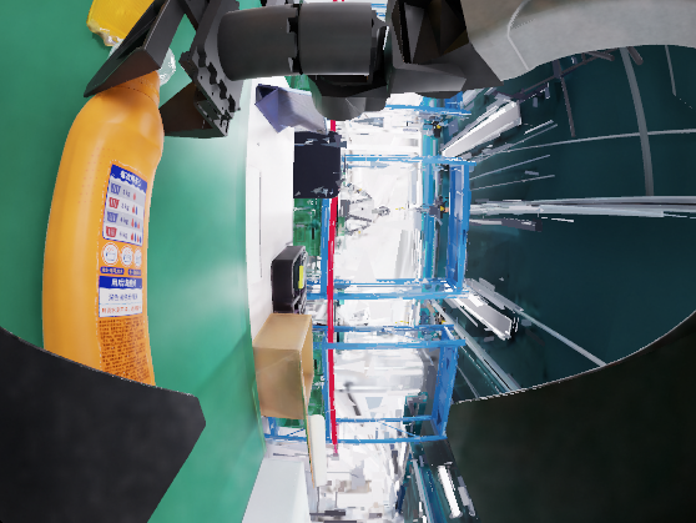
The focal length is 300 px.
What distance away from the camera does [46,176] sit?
131 mm

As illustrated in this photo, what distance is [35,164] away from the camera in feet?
0.389

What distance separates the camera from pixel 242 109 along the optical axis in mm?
511

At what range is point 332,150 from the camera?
1.770 metres

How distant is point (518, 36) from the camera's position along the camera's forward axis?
0.120 metres

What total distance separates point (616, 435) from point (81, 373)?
3.09 inches

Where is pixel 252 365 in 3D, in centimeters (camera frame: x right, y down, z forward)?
(-21.2, 23.1, 62.5)

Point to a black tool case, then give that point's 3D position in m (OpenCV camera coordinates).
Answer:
(286, 272), at (-0.173, 0.032, 0.839)

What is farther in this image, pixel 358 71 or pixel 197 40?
pixel 358 71

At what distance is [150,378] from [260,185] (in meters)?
0.610

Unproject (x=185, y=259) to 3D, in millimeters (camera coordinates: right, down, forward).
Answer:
(-212, -2, 355)

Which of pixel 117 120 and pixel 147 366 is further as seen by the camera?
pixel 147 366

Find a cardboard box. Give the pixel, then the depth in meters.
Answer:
[292,350], 0.648 meters

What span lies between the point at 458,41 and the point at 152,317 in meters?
0.367

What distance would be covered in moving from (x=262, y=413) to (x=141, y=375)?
61.8cm

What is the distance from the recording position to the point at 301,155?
5.834 ft

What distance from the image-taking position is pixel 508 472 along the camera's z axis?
42mm

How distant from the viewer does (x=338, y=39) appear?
155mm

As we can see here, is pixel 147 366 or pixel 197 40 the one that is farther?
pixel 147 366

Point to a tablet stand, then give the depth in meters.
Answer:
[286, 107], 0.675 meters
